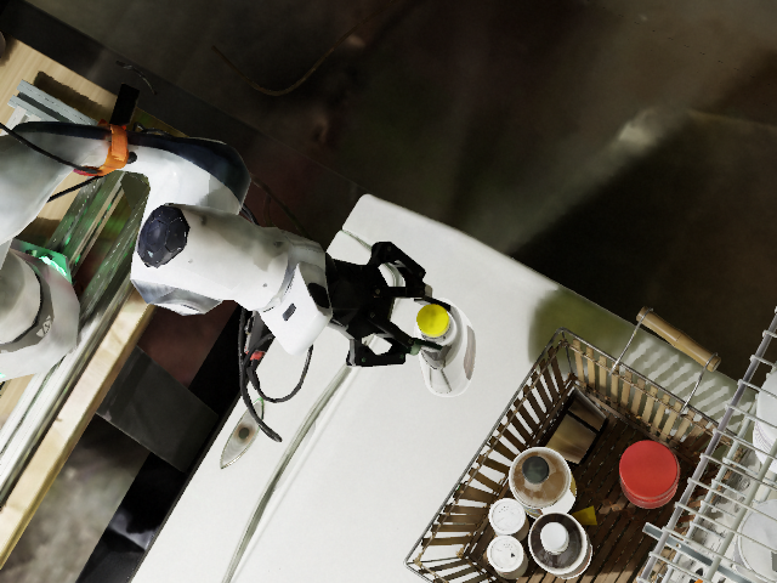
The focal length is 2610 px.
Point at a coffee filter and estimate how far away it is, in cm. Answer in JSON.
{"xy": [580, 422], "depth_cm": 296.7}
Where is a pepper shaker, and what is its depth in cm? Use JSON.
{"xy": [509, 550], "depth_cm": 293.9}
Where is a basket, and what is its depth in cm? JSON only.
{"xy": [673, 335], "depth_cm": 293.4}
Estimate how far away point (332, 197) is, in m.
4.093
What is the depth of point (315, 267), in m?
2.634
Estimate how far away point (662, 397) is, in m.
3.053
